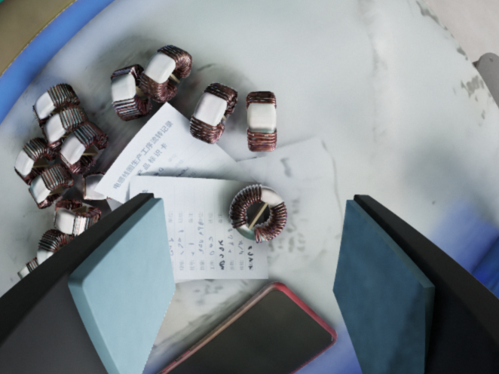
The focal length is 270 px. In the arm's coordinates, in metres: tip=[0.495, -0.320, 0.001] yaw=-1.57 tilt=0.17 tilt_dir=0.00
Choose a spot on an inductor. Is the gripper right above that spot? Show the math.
Inductor: pixel (270, 199)
Where the gripper would land: (255, 197)
Gap right in the picture ~ 0.009 m
Gap up in the picture ~ -0.001 m
Picture right, in the arm's axes = (cos(yaw), sin(yaw)) = (cos(-1.57), sin(-1.57)) = (0.001, -1.000)
Picture up, in the arm's axes = (-sin(yaw), cos(yaw)) = (1.000, 0.001)
Move = gap right * picture right + gap up * picture up = 0.009 * (0.001, -1.000) + (-0.001) * (1.000, 0.001) = (-0.001, -0.009) m
Target = tip + move = (0.495, -0.320) + (-0.001, -0.009) = (0.494, -0.329) m
Distance to move = sqrt((-0.001)**2 + (-0.009)**2) = 0.009 m
Lined up (within 0.02 m)? 0.009 < 0.02, so yes
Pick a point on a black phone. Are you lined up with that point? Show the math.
Black phone: pixel (221, 373)
Where the gripper would land: (255, 197)
Gap right in the picture ~ -0.028 m
Gap up in the picture ~ -0.153 m
Picture right, in the arm's axes = (cos(yaw), sin(yaw)) = (cos(-1.57), sin(-1.57)) = (0.001, -1.000)
Picture up, in the arm's axes = (-sin(yaw), cos(yaw)) = (1.000, 0.001)
Move = gap right * picture right + gap up * picture up = -0.028 * (0.001, -1.000) + (-0.153) * (1.000, 0.001) = (-0.153, 0.028) m
Target = tip + move = (0.495, -0.320) + (-0.153, 0.028) = (0.342, -0.292) m
Distance to move = sqrt((-0.153)**2 + 0.028**2) = 0.156 m
Lined up (within 0.02 m)? 0.156 >= 0.02, so no
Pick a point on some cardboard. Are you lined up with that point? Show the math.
Cardboard: pixel (31, 2)
Where the gripper would land: (255, 197)
Gap right in the picture ~ -0.166 m
Gap up in the picture ~ 0.156 m
Picture right, in the arm's axes = (cos(yaw), sin(yaw)) = (cos(-1.57), sin(-1.57)) = (0.001, -1.000)
Picture up, in the arm's axes = (-sin(yaw), cos(yaw)) = (1.000, 0.001)
Move = gap right * picture right + gap up * picture up = -0.166 * (0.001, -1.000) + 0.156 * (1.000, 0.001) = (0.156, 0.166) m
Target = tip + move = (0.495, -0.320) + (0.156, 0.166) = (0.651, -0.154) m
Distance to move = sqrt(0.156**2 + 0.166**2) = 0.228 m
Lined up (within 0.02 m)? 0.228 >= 0.02, so no
